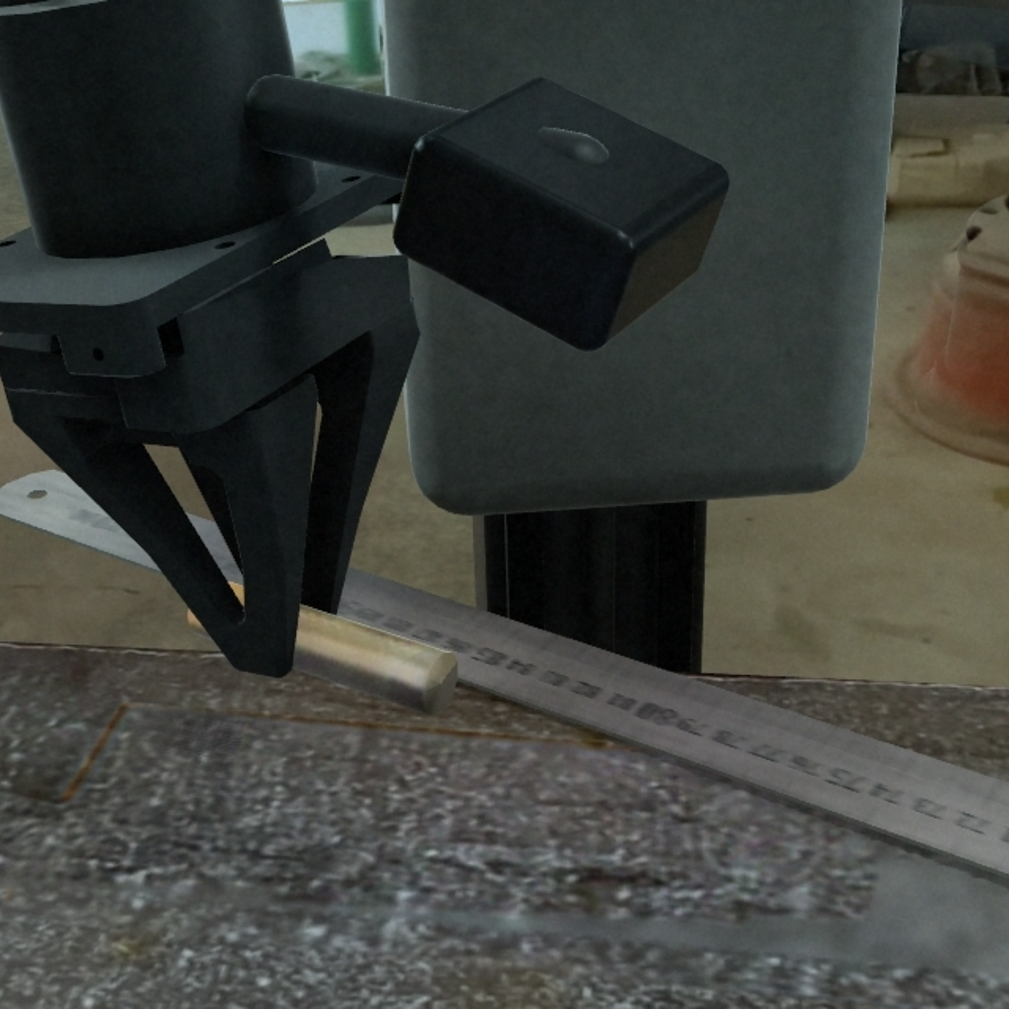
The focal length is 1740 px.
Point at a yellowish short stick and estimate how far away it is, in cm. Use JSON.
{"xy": [391, 675], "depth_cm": 35.9}
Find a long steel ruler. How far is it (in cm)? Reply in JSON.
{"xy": [607, 686], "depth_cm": 43.9}
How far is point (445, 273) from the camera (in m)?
0.287
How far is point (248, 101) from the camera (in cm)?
31.4
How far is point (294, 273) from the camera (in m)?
0.327
